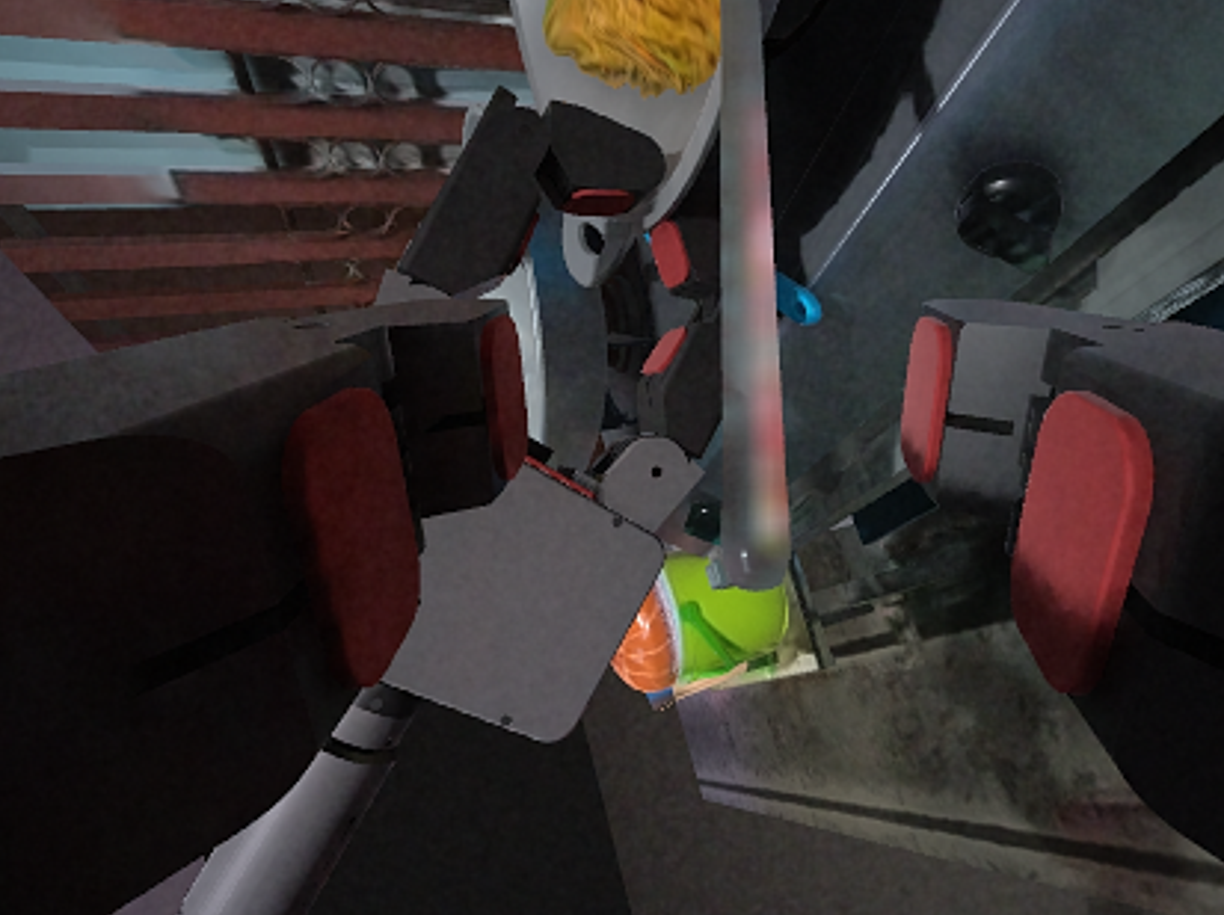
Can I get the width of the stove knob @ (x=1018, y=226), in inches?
About 1.8 inches.
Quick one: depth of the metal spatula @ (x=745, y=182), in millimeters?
About 161 millimeters.
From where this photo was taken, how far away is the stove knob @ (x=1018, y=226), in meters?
About 0.292 meters.
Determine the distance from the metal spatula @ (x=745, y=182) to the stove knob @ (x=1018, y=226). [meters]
About 0.189 meters.
